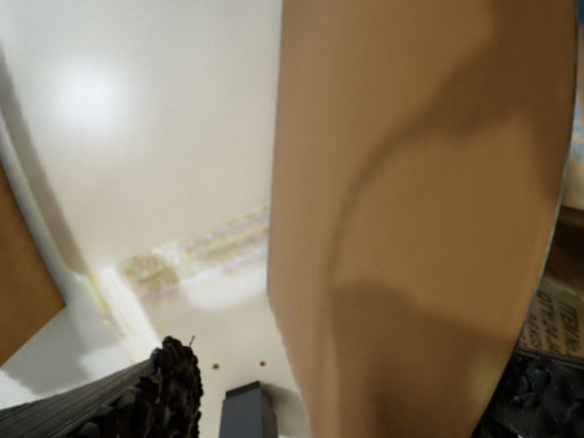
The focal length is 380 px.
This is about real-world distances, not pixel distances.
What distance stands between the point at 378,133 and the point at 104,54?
30.0 centimetres

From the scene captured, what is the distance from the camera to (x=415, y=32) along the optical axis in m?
0.077

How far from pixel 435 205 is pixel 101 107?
32.2 centimetres

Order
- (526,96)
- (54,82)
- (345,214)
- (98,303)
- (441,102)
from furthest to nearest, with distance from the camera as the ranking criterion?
1. (98,303)
2. (54,82)
3. (345,214)
4. (441,102)
5. (526,96)

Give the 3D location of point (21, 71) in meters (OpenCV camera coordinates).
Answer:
(-0.261, -0.149, 0.288)

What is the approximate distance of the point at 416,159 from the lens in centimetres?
8.2

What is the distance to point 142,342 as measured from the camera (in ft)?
1.139

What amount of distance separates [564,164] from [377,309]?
0.239 feet

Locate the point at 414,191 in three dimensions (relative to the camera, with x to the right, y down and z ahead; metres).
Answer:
(0.028, -0.006, 0.083)

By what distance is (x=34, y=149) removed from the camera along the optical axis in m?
0.303

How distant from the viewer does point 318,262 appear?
17.5 centimetres

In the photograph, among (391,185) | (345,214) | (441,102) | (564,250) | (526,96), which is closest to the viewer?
(526,96)

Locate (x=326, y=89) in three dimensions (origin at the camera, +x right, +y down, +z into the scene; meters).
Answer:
(0.016, -0.058, 0.165)

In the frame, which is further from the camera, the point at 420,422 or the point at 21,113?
the point at 21,113

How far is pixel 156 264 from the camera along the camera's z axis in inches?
13.19

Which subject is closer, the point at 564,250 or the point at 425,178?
the point at 425,178

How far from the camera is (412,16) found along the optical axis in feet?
0.253

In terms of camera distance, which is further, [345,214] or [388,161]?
[345,214]

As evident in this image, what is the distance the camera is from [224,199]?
0.331 metres

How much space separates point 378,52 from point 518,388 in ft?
0.301

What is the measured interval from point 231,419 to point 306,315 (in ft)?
0.620

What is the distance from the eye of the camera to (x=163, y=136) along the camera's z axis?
0.316m

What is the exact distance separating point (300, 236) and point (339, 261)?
0.234 feet
